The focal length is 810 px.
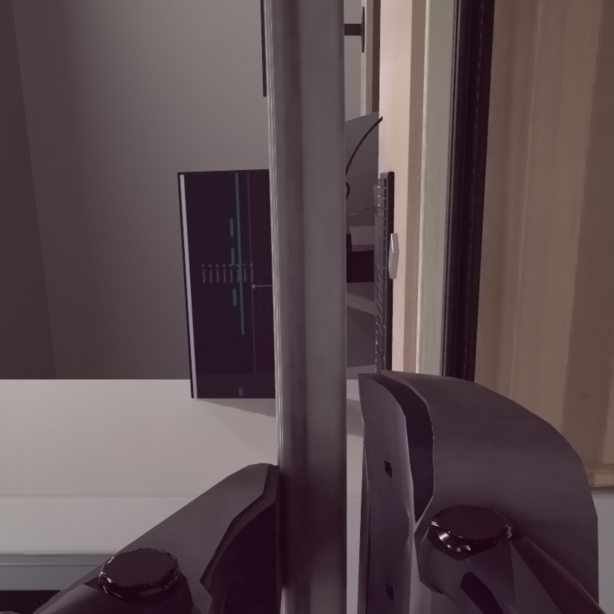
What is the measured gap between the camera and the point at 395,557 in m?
0.103

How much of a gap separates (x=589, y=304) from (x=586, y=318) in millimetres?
23

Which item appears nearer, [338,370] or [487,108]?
[338,370]

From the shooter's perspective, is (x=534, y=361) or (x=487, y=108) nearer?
(x=487, y=108)

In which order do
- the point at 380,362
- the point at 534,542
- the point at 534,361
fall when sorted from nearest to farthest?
the point at 534,542
the point at 534,361
the point at 380,362

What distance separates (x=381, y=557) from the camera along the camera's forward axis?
107mm

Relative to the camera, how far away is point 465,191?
0.995 m

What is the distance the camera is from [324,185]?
0.378 feet

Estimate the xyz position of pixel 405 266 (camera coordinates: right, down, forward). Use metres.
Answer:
(0.162, -0.066, 1.330)

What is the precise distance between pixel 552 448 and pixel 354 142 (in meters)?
2.008

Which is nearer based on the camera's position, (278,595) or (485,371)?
(278,595)

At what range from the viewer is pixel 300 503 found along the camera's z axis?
0.122 m

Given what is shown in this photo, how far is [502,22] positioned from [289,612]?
128.3cm

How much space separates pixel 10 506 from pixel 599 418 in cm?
105.7

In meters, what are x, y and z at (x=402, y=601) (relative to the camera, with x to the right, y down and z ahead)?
(0.012, 0.038, 0.101)

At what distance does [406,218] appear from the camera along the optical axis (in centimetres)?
131.6

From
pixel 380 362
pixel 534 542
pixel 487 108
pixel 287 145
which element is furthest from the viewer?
pixel 380 362

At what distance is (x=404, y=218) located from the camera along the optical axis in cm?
135.2

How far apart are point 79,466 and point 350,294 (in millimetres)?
845

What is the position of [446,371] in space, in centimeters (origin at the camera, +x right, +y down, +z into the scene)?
(18.0, 8.3, 103.7)

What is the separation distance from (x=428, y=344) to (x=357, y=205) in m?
0.821

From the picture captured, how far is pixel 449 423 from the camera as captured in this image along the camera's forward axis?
0.089 meters

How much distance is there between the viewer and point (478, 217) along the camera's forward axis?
990mm
